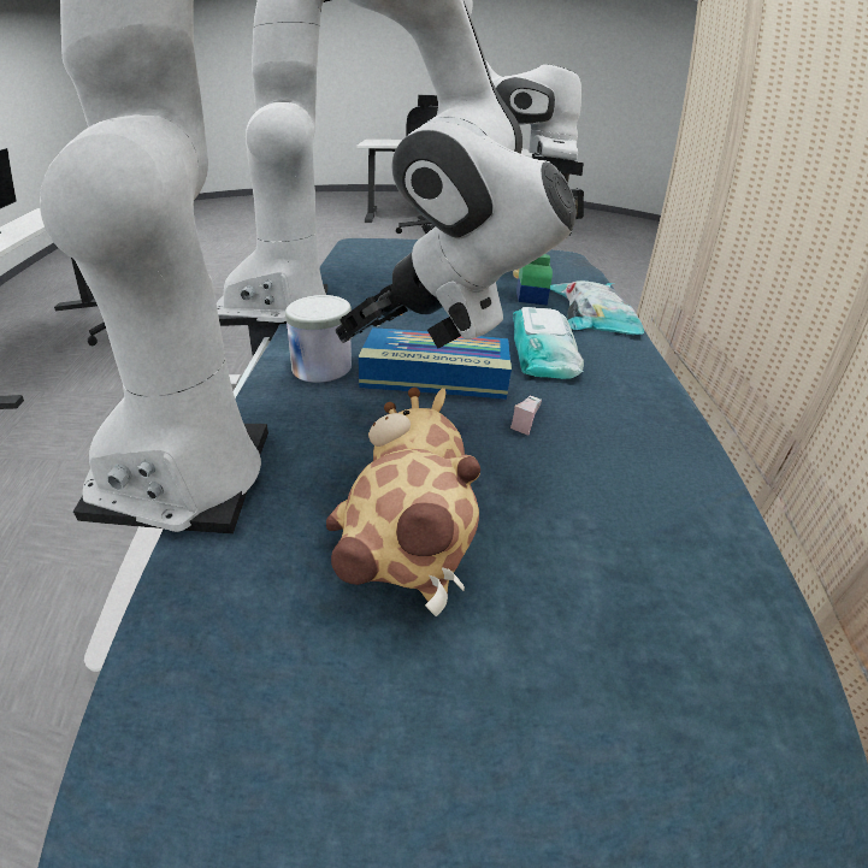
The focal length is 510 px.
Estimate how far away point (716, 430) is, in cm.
141.6
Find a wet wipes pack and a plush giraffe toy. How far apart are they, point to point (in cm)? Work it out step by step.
Wet wipes pack: pixel (537, 348), depth ≈ 74.8 cm
Plush giraffe toy: pixel (427, 502), depth ≈ 38.5 cm
Offset in the image plane ≈ 26.4 cm
Depth offset = 74.8 − 38.5 = 36.3 cm
Total distance = √(offset in the image plane² + depth offset²) = √(26.4² + 36.3²) = 44.9 cm
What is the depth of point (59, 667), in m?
1.025
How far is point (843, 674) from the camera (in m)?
0.869
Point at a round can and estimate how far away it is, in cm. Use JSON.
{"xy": [310, 348], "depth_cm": 68.3}
